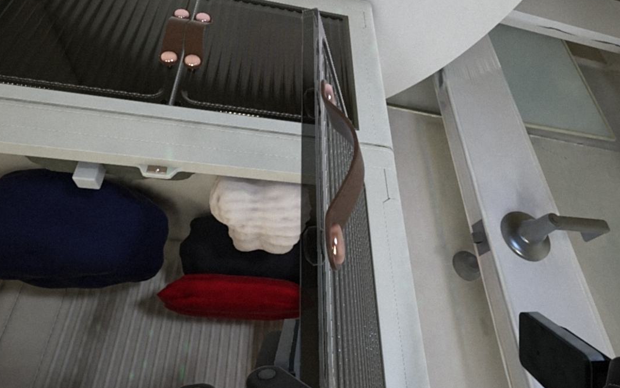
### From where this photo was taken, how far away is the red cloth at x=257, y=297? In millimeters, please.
Around 411 mm.

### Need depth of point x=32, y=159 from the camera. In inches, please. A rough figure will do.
Around 14 in.

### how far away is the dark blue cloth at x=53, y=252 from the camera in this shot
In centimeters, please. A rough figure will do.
Around 36 cm.

